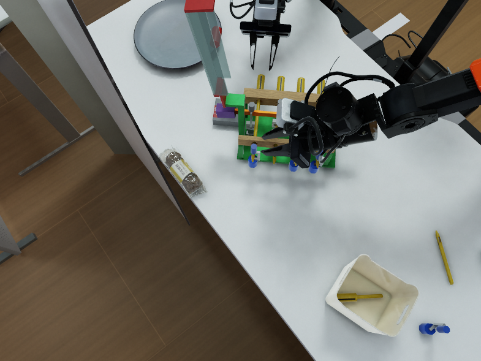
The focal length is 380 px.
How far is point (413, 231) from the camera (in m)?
0.798
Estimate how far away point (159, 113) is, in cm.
91.1
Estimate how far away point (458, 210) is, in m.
0.810
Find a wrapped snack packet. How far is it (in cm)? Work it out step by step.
Pixel: (191, 178)
Edge pixels: (165, 149), (199, 194)
Span in the image = sqrt((199 - 165)^2 + (194 - 149)^2) = 56 px
Physical span ≈ 12.8 cm
Depth = focal length * physical span / span in the image = 380 * 12.8 / 56 = 86.9 cm
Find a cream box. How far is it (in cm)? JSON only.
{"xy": [364, 273], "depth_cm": 75.4}
